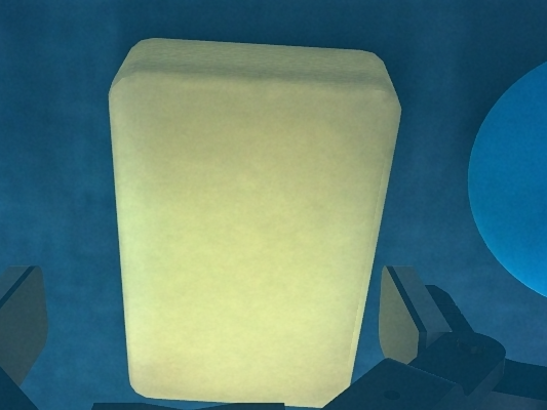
Measure how far the yellow sponge at <205, 238> and point <155, 64> are from each other. A rough figure will do.
Answer:
About 5 cm
How much distance lies between point <213, 22> and point <1, 395>, point to point? A rough figure will do.
Answer:
About 11 cm
Guess how far the yellow sponge at <205, 238> is from the lens. A rough figure will do.
Answer:
About 17 cm
How far is point <366, 100> located from point <534, 250>? A rough figure will do.
Answer:
About 5 cm
Point <170, 158> or point <1, 395>, which one's closer?
Answer:
Point <1, 395>
Is point <213, 22> nearer to the camera than point <534, 250>, or the other way round?
Answer:
Point <534, 250>
Distance of point <173, 110> from the lens? A rough figure will do.
Answer:
About 15 cm
